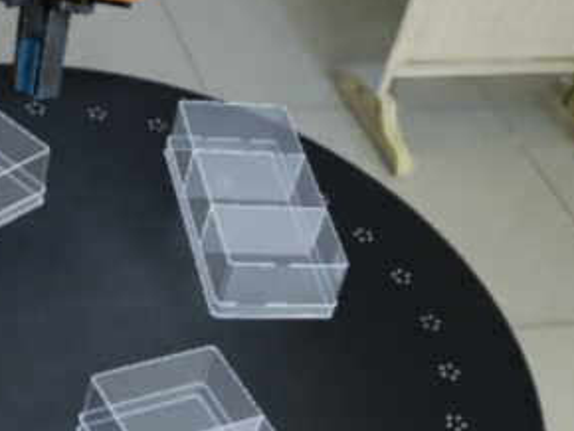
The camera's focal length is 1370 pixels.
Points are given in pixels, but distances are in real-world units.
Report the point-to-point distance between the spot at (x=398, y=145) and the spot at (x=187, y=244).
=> about 1.467 meters
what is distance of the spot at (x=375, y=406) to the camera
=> about 1.019 meters
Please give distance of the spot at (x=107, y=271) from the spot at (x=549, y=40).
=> about 1.743 meters
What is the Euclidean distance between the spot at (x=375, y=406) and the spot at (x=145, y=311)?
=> about 0.187 meters
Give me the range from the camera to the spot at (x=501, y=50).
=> about 2.606 meters
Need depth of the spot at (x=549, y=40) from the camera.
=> about 2.639 meters
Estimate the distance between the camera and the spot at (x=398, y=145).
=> about 2.539 meters
